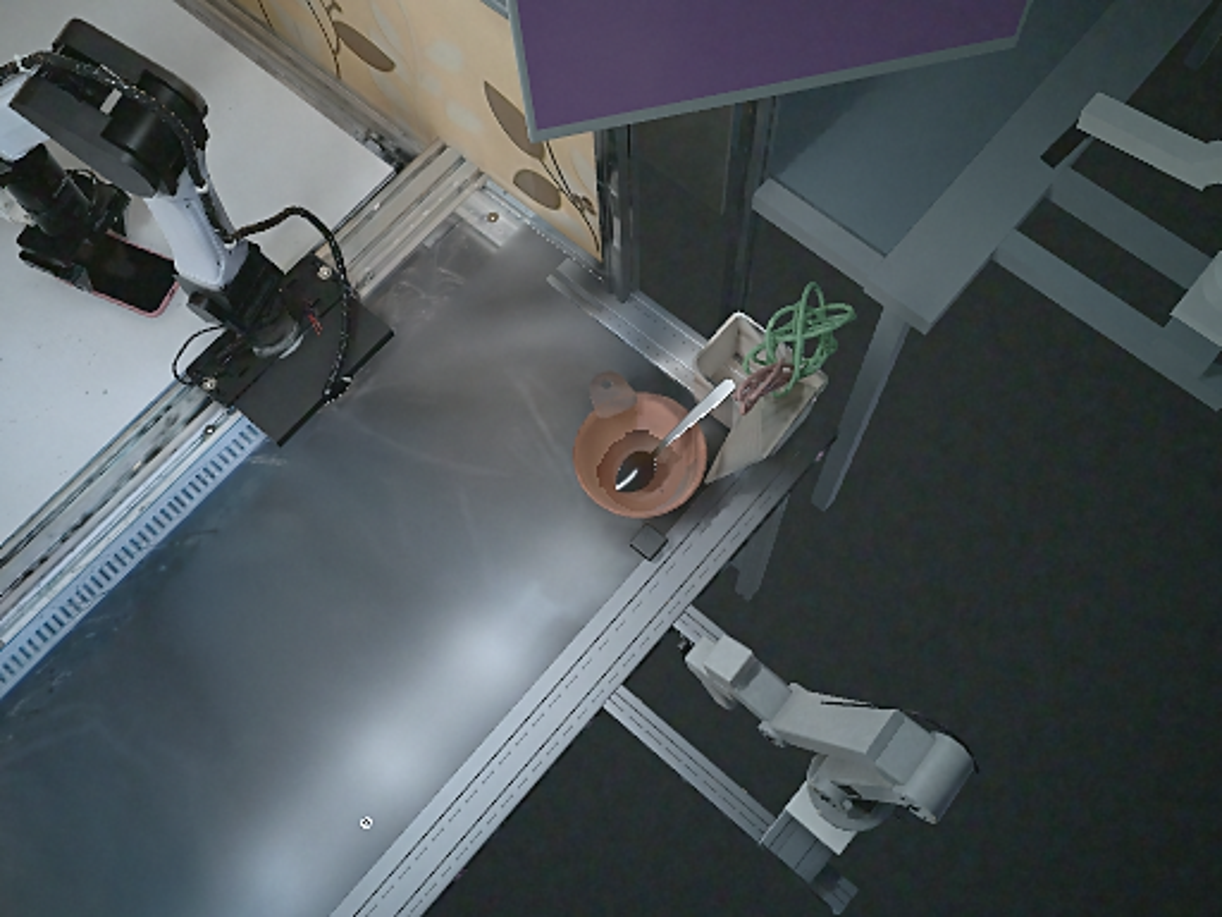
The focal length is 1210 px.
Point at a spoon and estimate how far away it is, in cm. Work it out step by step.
Position in the image: (640, 471)
Edges: (618, 489), (727, 379)
Apparent size = √((727 − 618)² + (489 − 379)²) = 155 px
Physical size ≈ 16.8 cm
Depth = focal length × physical size / apparent size = 1210 × 16.8 / 155 = 131.1 cm
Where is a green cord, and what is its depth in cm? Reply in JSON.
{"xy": [798, 352], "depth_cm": 116.4}
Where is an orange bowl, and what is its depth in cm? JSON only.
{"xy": [597, 462], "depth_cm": 129.6}
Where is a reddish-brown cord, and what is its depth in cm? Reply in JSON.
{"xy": [748, 385], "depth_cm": 112.7}
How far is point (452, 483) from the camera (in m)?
1.310
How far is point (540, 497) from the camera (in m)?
1.301
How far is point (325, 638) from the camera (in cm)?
125.5
